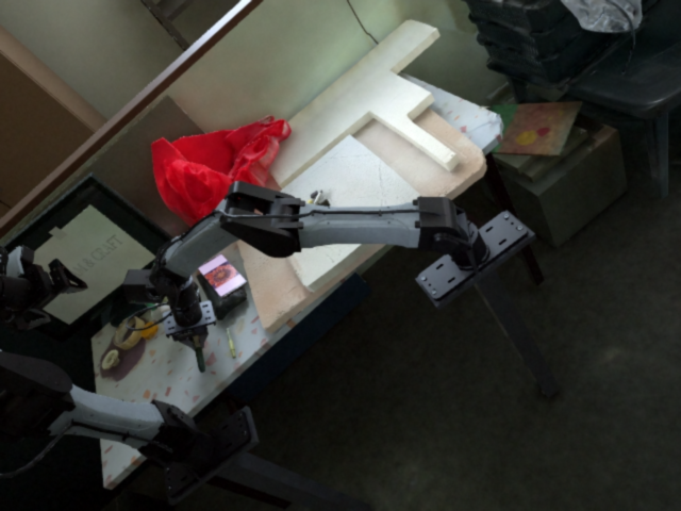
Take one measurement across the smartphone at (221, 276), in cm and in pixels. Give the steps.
Actual span: about 6.9 cm
Edge pixels: (211, 285), (233, 267)
Span in the image = sqrt((233 - 211)^2 + (285 - 267)^2) = 28 px
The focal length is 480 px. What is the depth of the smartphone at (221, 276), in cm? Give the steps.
Depth = focal length * actual span / span in the image = 480 * 6.9 / 28 = 118.3 cm
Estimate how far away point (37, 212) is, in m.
1.245
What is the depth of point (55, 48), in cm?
228.8
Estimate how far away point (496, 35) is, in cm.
138.8
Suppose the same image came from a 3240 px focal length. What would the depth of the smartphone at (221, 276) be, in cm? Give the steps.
Depth = focal length * actual span / span in the image = 3240 * 6.9 / 28 = 798.4 cm
